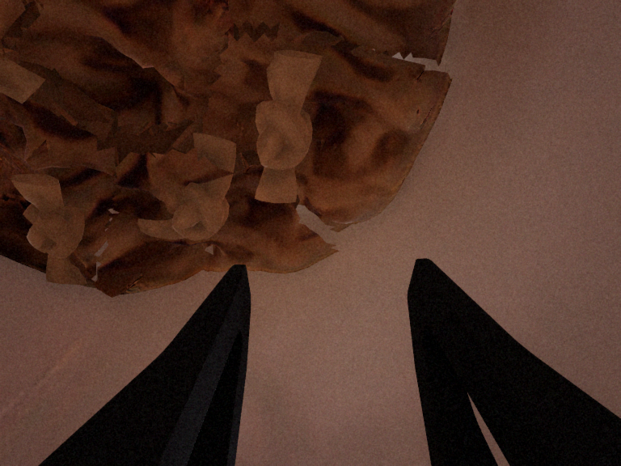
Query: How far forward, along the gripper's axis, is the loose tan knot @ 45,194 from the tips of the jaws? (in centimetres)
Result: The loose tan knot @ 45,194 is 7.3 centimetres ahead.
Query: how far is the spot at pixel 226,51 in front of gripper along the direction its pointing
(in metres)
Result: About 0.076 metres, forward only.
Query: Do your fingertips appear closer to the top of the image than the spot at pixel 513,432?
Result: Yes.
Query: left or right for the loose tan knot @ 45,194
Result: Looks like left.
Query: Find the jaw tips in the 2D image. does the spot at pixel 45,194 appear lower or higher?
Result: The spot at pixel 45,194 is higher in the 2D image.
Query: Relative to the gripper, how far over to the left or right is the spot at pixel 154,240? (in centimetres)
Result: My estimate is 8.8 centimetres left.
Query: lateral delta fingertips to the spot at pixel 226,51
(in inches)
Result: Looks like 1.3 inches left.
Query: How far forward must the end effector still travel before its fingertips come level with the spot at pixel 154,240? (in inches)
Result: Close to 3.5 inches.
